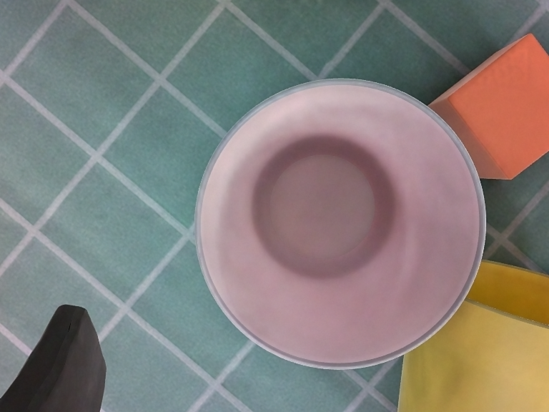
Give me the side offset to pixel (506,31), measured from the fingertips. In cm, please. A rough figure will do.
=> 7 right
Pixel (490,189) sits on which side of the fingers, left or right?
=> right
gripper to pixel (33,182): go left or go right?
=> left
